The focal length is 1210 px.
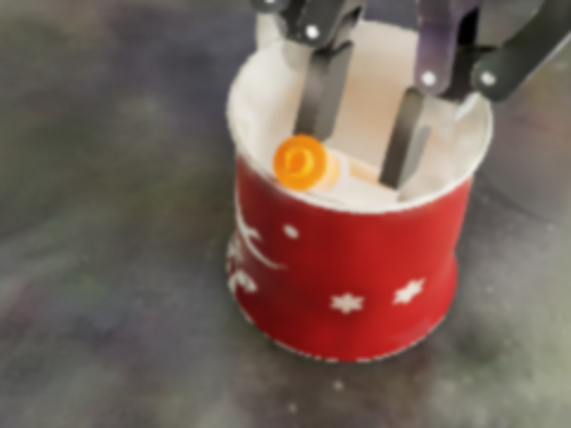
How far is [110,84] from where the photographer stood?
0.559m

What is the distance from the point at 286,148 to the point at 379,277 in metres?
0.064

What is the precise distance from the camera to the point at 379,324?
1.500ft

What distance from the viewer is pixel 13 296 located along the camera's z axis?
48.2 cm

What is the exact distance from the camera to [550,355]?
1.553 feet

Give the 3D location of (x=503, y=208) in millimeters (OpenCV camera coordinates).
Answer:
(92, -3, 520)

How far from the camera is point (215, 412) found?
1.483 ft

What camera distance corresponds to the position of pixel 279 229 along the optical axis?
42.4 centimetres

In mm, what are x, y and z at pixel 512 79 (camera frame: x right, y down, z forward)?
(70, -41, 376)

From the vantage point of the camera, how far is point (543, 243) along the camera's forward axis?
0.508 m

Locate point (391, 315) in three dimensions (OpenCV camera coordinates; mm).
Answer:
(39, 38, 455)

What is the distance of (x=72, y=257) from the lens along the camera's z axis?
49.5cm

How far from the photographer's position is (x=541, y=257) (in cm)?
50.3
